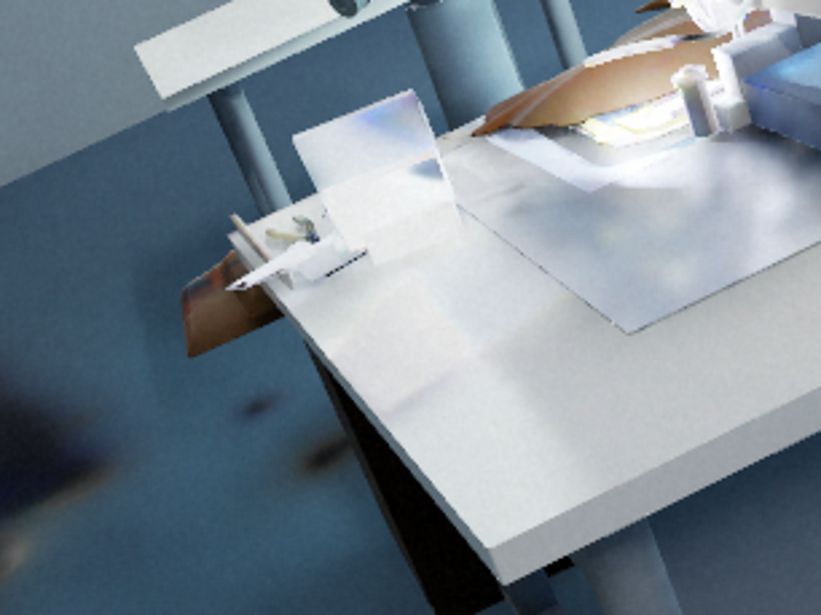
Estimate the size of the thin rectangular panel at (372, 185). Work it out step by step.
True span ≈ 16.1 cm
Opposite edges: (324, 205), (440, 159)
Apparent span = √((440 - 324)² + (205 - 159)²) = 125 px
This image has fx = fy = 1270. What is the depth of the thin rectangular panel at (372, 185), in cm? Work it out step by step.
Depth = focal length × true span / apparent span = 1270 × 16.1 / 125 = 163.6 cm
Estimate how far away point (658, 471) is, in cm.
106.9
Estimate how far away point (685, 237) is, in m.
1.41
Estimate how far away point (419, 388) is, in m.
1.36
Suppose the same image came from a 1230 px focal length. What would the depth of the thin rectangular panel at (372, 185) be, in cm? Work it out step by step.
Depth = focal length × true span / apparent span = 1230 × 16.1 / 125 = 158.4 cm
